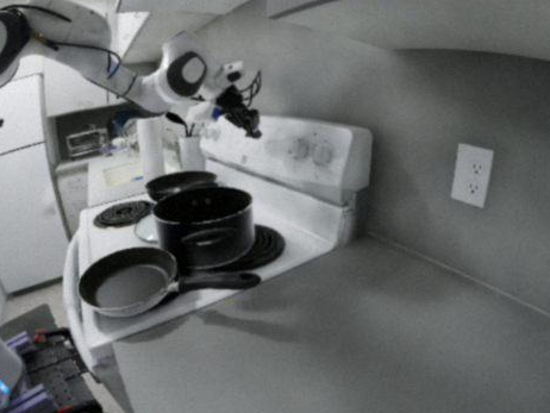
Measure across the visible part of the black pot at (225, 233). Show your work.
Actual size ≈ 20.6 cm
Opposite edges: (157, 235), (253, 214)
Size in pixels = √((253 − 157)² + (235 − 214)²) = 98 px
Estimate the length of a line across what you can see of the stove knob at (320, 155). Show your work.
Actual size ≈ 5.5 cm
Opposite edges: (318, 166), (324, 142)
Size in pixels = √((324 − 318)² + (166 − 142)²) = 25 px
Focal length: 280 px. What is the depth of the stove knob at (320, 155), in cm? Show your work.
Depth = focal length × actual size / size in pixels = 280 × 5.5 / 25 = 61.6 cm
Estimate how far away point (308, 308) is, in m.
0.45
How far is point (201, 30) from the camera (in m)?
1.15
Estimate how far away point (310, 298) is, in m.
0.48
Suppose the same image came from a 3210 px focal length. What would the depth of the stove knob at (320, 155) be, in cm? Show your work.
Depth = focal length × actual size / size in pixels = 3210 × 5.5 / 25 = 706.2 cm
